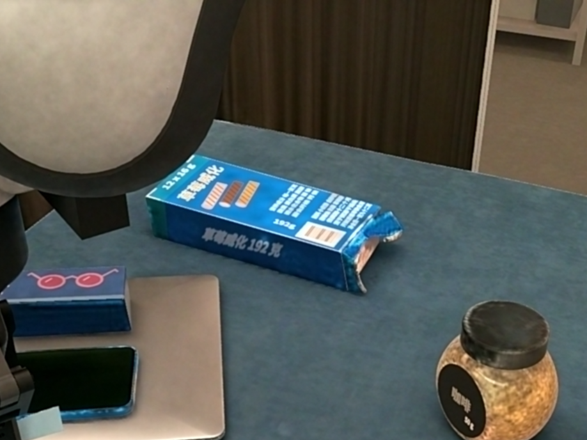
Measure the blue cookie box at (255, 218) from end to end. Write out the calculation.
Physical span ≈ 22.4 cm
Edges: (153, 189), (372, 251)
Apparent span = √((372 − 153)² + (251 − 189)²) = 228 px
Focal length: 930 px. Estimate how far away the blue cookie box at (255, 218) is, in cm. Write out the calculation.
Depth = focal length × physical span ÷ apparent span = 930 × 22.4 ÷ 228 = 91.4 cm
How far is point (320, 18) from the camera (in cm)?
142.4
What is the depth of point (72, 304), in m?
0.745
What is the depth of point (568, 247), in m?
0.960
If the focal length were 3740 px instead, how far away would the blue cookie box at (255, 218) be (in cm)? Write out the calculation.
Depth = focal length × physical span ÷ apparent span = 3740 × 22.4 ÷ 228 = 367.4 cm
